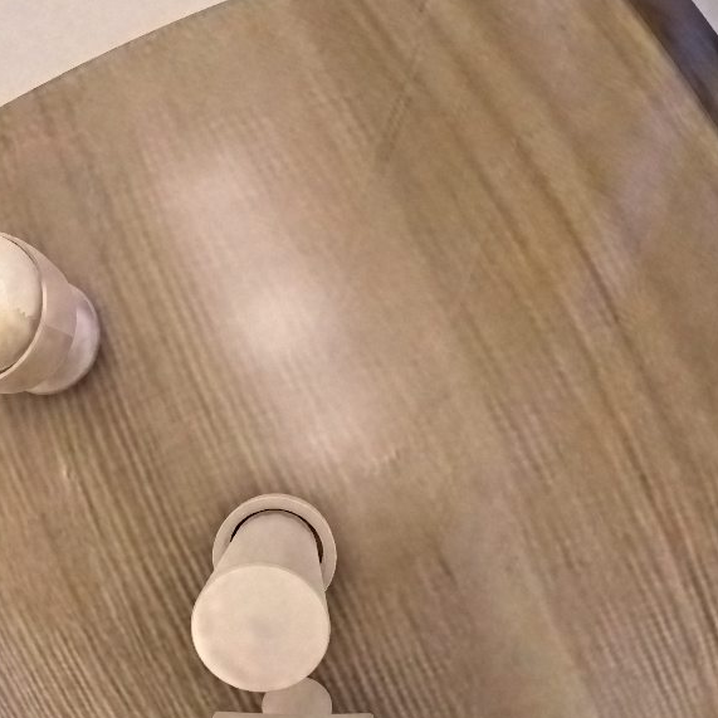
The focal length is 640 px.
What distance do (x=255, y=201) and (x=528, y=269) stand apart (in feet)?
0.341

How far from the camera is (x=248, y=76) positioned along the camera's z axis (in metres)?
0.234

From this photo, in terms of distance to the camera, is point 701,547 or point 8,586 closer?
point 8,586

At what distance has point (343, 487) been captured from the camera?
21.7 cm

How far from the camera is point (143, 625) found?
205mm

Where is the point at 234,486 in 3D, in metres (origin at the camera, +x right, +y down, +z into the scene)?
(-0.042, 0.044, 0.214)

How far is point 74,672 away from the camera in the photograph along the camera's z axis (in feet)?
0.655

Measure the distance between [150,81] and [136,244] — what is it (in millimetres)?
70

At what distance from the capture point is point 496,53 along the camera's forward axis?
0.244m

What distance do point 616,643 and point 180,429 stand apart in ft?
0.600

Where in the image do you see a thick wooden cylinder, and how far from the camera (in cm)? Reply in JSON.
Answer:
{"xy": [267, 586], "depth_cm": 12.3}

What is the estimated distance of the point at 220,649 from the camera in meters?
0.121

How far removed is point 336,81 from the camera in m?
0.236

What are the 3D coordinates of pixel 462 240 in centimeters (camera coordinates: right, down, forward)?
(3.8, -4.3, 23.2)

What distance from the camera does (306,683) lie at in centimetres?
20.3

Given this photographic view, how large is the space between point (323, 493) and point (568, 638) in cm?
10.8

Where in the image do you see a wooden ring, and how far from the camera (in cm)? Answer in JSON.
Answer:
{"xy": [248, 508], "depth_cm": 19.8}
